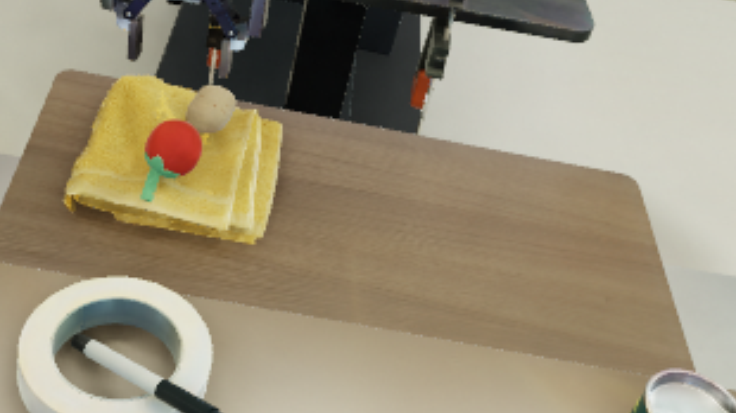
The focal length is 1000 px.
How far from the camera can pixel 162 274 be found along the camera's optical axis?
33.26 inches

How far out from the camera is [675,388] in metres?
0.644

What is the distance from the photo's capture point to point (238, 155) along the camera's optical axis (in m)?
0.947

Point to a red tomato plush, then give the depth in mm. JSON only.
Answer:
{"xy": [181, 145], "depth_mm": 869}

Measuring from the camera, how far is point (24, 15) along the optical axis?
89.08 inches

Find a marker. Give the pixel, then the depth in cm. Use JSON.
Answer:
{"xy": [96, 352], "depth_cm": 59.4}

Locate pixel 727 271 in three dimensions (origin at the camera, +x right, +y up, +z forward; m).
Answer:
(0.755, -0.136, 2.158)

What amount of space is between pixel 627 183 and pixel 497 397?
1.634 feet

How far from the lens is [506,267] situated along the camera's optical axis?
3.134 feet

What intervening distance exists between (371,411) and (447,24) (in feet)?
2.058

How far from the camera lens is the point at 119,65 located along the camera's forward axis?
86.85 inches

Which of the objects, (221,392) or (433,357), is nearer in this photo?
(221,392)

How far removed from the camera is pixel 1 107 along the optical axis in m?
2.012

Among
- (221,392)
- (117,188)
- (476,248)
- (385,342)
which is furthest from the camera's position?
(476,248)

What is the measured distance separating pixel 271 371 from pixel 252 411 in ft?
0.111

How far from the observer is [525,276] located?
37.48 inches

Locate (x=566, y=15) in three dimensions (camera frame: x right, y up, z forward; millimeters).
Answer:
(235, 228, 1198)

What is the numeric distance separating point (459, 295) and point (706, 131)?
182.1 cm
